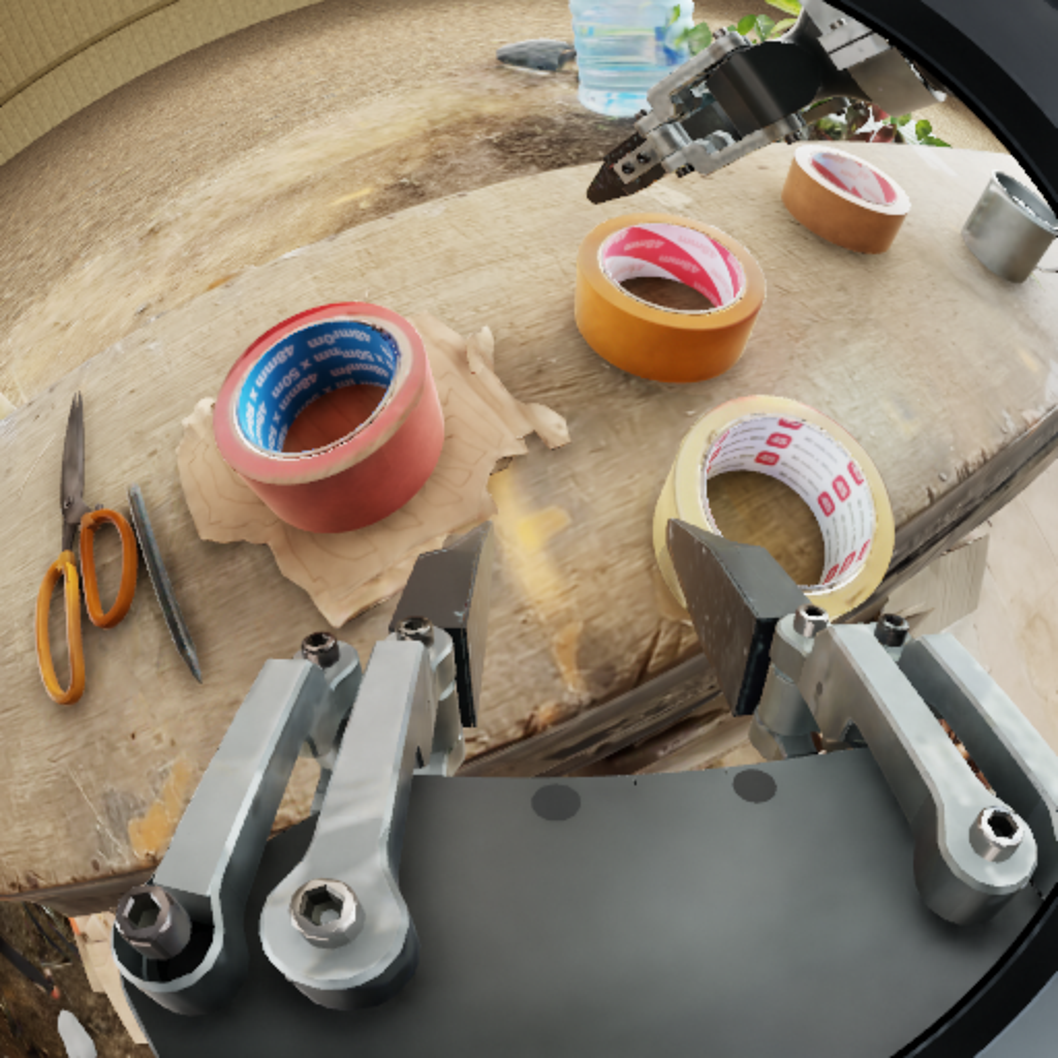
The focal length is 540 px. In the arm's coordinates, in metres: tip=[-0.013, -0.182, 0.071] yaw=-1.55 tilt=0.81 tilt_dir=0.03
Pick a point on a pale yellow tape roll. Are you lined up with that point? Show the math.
Pale yellow tape roll: pixel (800, 457)
Spot straight below the gripper: (565, 622)
Gap right in the image ~ 0.112 m
Gap up in the image ~ 0.067 m
Image right, in the arm's axes = (cos(yaw), sin(yaw)) = (cos(-1.55), sin(-1.55)) = (0.021, -1.000)
Image up, in the arm's axes = (-sin(yaw), cos(yaw)) = (1.000, 0.021)
Move = gap right * image right + gap up * image up = 0.112 * (0.021, -1.000) + 0.067 * (1.000, 0.021) = (0.069, -0.111) m
New position = tip + move = (-0.013, -0.182) + (0.069, -0.111) = (0.056, -0.293) m
Length of the move = sqrt(0.069**2 + (-0.111)**2) = 0.131 m
Lined up (within 0.02 m)? 0.131 >= 0.02, so no
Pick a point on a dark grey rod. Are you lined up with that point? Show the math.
Dark grey rod: pixel (158, 571)
Spot straight below the gripper: (565, 622)
Gap right in the image ~ -0.204 m
Gap up in the image ~ 0.020 m
Image right, in the arm's axes = (cos(yaw), sin(yaw)) = (cos(-1.55), sin(-1.55)) = (0.021, -1.000)
Image up, in the arm's axes = (-sin(yaw), cos(yaw)) = (1.000, 0.021)
Move = gap right * image right + gap up * image up = -0.204 * (0.021, -1.000) + 0.020 * (1.000, 0.021) = (0.016, 0.204) m
New position = tip + move = (-0.013, -0.182) + (0.016, 0.204) = (0.003, 0.022) m
Length of the move = sqrt(0.016**2 + 0.204**2) = 0.205 m
Lined up (within 0.02 m)? 0.205 >= 0.02, so no
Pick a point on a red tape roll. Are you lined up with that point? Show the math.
Red tape roll: pixel (253, 416)
Spot straight below the gripper: (565, 622)
Gap right in the image ~ -0.142 m
Gap up in the image ~ 0.086 m
Image right, in the arm's axes = (cos(yaw), sin(yaw)) = (cos(-1.55), sin(-1.55)) = (0.021, -1.000)
Image up, in the arm's axes = (-sin(yaw), cos(yaw)) = (1.000, 0.021)
Move = gap right * image right + gap up * image up = -0.142 * (0.021, -1.000) + 0.086 * (1.000, 0.021) = (0.083, 0.144) m
New position = tip + move = (-0.013, -0.182) + (0.083, 0.144) = (0.070, -0.038) m
Length of the move = sqrt(0.083**2 + 0.144**2) = 0.166 m
Lined up (within 0.02 m)? 0.166 >= 0.02, so no
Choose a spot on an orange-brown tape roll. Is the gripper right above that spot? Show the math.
Orange-brown tape roll: pixel (823, 205)
Spot straight below the gripper: (565, 622)
Gap right in the image ~ 0.209 m
Gap up in the image ~ 0.292 m
Image right, in the arm's axes = (cos(yaw), sin(yaw)) = (cos(-1.55), sin(-1.55)) = (0.021, -1.000)
Image up, in the arm's axes = (-sin(yaw), cos(yaw)) = (1.000, 0.021)
Move = gap right * image right + gap up * image up = 0.209 * (0.021, -1.000) + 0.292 * (1.000, 0.021) = (0.296, -0.203) m
New position = tip + move = (-0.013, -0.182) + (0.296, -0.203) = (0.283, -0.385) m
Length of the move = sqrt(0.296**2 + (-0.203)**2) = 0.359 m
Lined up (within 0.02 m)? 0.359 >= 0.02, so no
